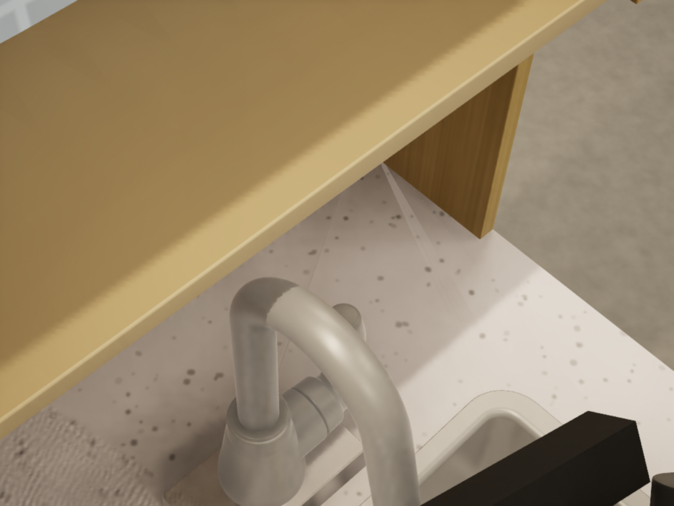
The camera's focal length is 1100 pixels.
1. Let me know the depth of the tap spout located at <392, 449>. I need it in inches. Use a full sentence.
The tap spout located at <392, 449> lies at roughly 15.2 inches from the camera.
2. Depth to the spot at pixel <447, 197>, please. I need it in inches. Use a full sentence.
The camera sees the spot at pixel <447, 197> at a depth of 25.6 inches.
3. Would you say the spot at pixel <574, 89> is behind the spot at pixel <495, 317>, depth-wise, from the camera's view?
yes
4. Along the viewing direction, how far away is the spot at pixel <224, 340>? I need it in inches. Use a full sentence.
The camera is separated from the spot at pixel <224, 340> by 23.8 inches.
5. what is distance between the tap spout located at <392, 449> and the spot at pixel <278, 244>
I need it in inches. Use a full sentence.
The actual distance between the tap spout located at <392, 449> and the spot at pixel <278, 244> is close to 10.8 inches.
